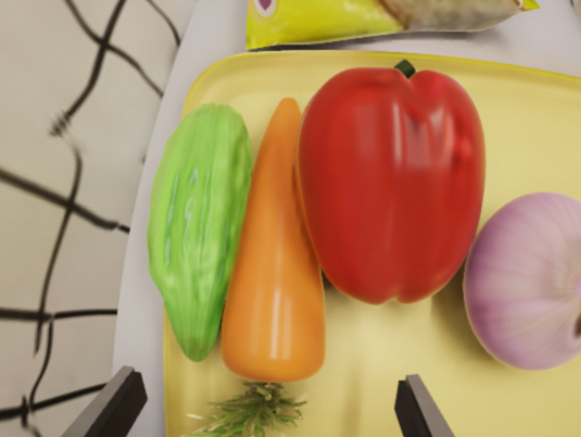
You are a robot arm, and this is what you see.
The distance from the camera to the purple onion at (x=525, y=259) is 0.11 m.
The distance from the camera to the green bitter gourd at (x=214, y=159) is 0.15 m.
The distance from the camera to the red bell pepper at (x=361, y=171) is 0.11 m.
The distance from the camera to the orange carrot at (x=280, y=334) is 0.13 m.
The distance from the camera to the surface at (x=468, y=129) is 0.11 m.
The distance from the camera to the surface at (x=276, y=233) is 0.15 m.
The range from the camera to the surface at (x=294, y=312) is 0.14 m.
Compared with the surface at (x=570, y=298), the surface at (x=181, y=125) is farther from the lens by 0.07 m.
